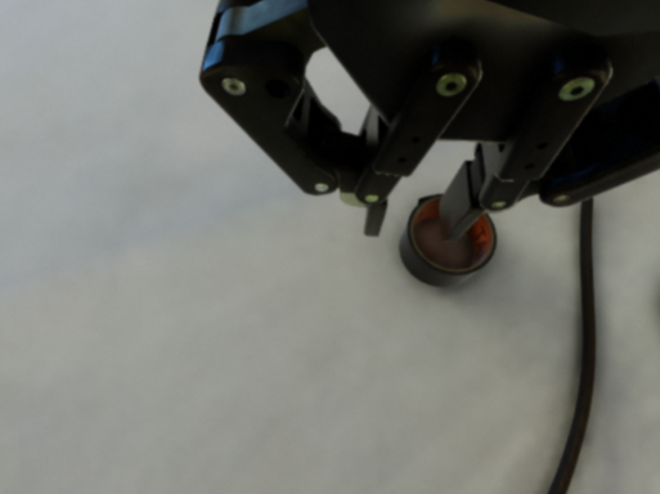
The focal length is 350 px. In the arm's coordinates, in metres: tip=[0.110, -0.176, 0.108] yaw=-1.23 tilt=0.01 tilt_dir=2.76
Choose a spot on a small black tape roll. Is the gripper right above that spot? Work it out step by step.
Small black tape roll: at (421, 266)
Going straight down, the gripper lands at: (394, 252)
Offset right in the picture ≈ 0.012 m
Offset up in the picture ≈ -0.015 m
Picture right, in the arm's axes = (cos(yaw), sin(yaw)) = (cos(-1.23), sin(-1.23)) = (0.334, -0.942)
Picture up, in the arm's axes = (-sin(yaw), cos(yaw)) = (0.942, 0.334)
Move = offset right · picture right + offset up · picture up = 0.012 · (0.334, -0.942) + (-0.015) · (0.942, 0.334) = (-0.010, -0.016) m
New position = tip + move = (0.110, -0.176) + (-0.010, -0.016) = (0.100, -0.192) m
Length of the move = √((-0.010)² + (-0.016)²) = 0.019 m
Lined up (within 0.02 m)? 0.019 < 0.02, so yes
